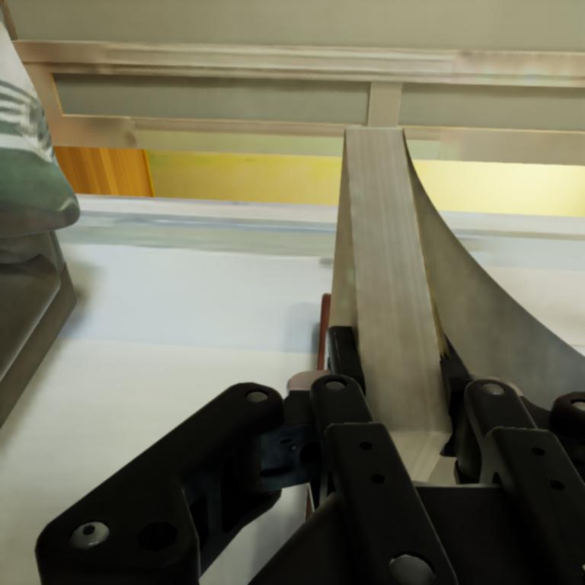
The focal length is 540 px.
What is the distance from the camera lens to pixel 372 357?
0.475 ft

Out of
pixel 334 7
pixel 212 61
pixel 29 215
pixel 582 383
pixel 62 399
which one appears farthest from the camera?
pixel 212 61

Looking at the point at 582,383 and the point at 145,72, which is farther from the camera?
the point at 145,72

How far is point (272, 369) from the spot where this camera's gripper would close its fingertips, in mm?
495

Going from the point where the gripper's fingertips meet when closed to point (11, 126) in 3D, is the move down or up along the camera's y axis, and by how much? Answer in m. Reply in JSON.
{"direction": "up", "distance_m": 0.171}

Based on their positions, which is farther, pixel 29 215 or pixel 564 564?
pixel 29 215

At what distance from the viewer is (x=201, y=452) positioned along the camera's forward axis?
10.0 centimetres

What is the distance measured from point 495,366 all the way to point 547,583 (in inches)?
4.21

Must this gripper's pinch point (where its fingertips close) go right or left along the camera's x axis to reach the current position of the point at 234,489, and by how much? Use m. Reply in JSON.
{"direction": "left", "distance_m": 0.042}

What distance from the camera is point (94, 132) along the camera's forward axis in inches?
66.27

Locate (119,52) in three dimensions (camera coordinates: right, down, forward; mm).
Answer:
(-482, -671, 1509)

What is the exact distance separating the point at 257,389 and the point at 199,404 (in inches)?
20.36

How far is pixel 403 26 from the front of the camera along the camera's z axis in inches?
55.90

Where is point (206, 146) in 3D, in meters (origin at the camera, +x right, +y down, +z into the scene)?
(-0.266, -0.453, 1.680)

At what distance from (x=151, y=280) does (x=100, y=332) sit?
0.116 m

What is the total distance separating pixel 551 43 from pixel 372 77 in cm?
46.5

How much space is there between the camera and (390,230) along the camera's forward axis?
0.175 meters

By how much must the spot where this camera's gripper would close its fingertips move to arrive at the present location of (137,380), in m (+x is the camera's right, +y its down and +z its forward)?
(-0.214, 0.085, 0.474)

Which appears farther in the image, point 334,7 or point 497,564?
point 334,7

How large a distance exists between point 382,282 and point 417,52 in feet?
4.786

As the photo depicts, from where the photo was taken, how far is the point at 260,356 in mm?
674

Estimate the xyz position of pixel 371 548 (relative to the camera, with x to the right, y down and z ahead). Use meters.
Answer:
(0.011, 0.035, 0.074)

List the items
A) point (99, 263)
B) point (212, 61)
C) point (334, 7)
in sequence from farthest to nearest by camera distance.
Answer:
point (212, 61), point (334, 7), point (99, 263)

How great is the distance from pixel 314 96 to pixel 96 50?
0.625 metres

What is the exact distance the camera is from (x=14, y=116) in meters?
0.499

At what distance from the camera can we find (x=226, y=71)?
60.01 inches

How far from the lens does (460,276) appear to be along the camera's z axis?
0.583ft
